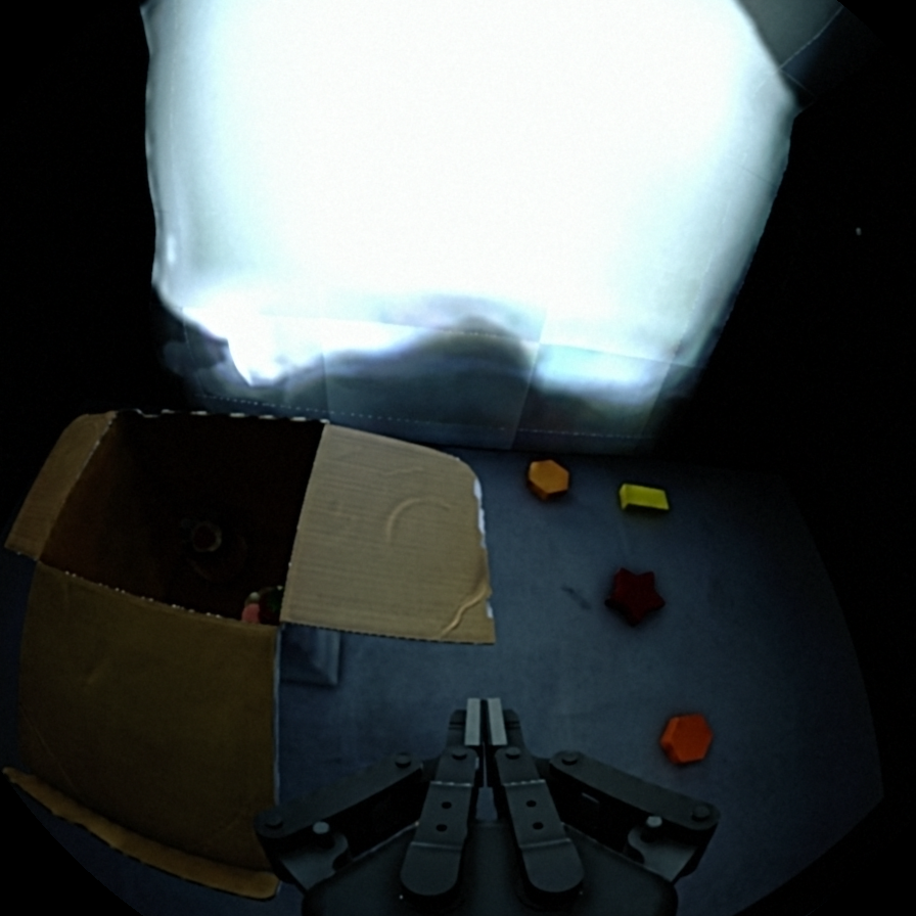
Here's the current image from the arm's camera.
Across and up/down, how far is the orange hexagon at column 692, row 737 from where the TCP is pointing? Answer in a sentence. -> Adjust 19.6 cm right and 13.8 cm down.
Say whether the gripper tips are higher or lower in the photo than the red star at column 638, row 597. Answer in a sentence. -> In the photo, the gripper tips appear lower than the red star at column 638, row 597.
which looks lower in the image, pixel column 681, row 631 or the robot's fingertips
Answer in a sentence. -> The robot's fingertips are lower in the image.
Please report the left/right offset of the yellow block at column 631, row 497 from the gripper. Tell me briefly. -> Something like 18.4 cm right.
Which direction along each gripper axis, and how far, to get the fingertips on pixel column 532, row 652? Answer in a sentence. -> It's 4.8 cm right, 5.2 cm down and 18.8 cm forward.
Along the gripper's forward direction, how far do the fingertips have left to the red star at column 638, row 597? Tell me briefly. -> 22.0 cm along the approach axis.
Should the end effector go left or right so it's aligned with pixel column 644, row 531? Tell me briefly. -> Going by the photo, right.
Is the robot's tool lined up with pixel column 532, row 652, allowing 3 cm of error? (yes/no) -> no
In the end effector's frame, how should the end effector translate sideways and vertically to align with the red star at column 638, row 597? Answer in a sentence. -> You'd move 16.1 cm right and 1.5 cm down.
